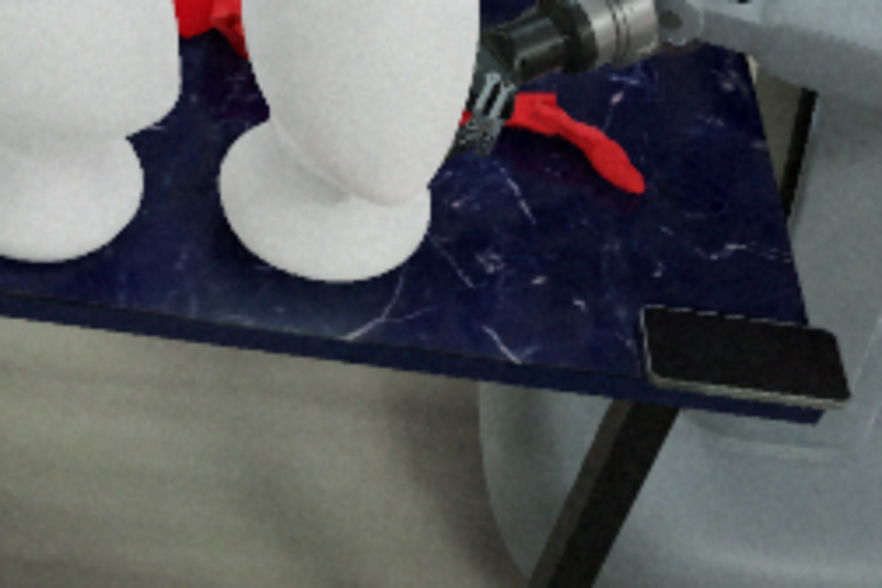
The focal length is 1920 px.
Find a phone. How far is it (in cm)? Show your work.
Position in the image: (778, 362)
Opposite edges: (640, 344), (846, 371)
Apparent size = sqrt((846 - 640)^2 + (371 - 344)^2) = 208 px
Real size: about 16.0 cm
Depth = focal length * real size / apparent size = 1920 * 16.0 / 208 = 147.7 cm
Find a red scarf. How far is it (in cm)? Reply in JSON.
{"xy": [544, 113], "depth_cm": 159.1}
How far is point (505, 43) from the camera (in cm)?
147.1
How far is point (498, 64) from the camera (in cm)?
146.9
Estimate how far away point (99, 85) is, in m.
1.335
